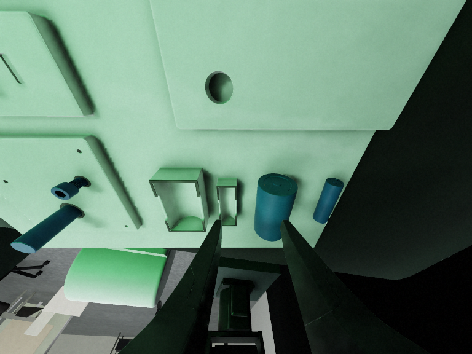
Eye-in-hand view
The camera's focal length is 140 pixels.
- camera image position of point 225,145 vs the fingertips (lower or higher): higher
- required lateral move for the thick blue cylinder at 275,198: right
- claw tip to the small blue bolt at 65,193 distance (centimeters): 14.6
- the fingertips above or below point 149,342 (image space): above
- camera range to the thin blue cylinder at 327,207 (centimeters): 14.0
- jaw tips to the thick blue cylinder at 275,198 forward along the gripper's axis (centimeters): 1.4
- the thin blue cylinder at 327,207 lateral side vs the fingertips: right
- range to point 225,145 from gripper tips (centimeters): 6.5
